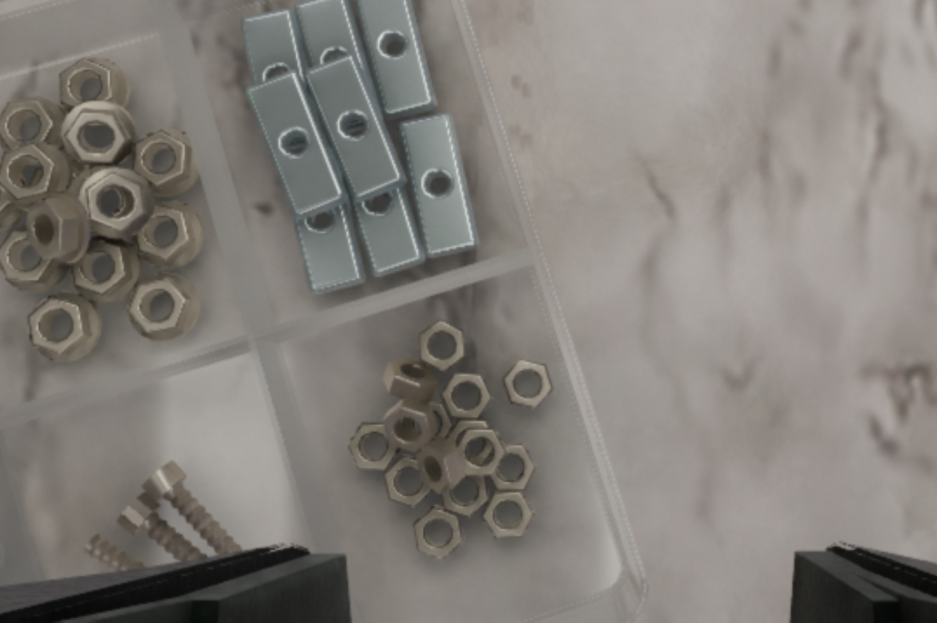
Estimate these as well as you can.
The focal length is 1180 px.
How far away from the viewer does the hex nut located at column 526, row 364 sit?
roughly 20.6 cm
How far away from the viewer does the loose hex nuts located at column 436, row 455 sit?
roughly 19.6 cm
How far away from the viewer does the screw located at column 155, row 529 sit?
roughly 19.8 cm
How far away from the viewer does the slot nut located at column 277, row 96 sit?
roughly 20.4 cm
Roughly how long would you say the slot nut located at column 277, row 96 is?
roughly 2.5 cm
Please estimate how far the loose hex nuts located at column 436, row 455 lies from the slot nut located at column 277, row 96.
roughly 6.8 cm
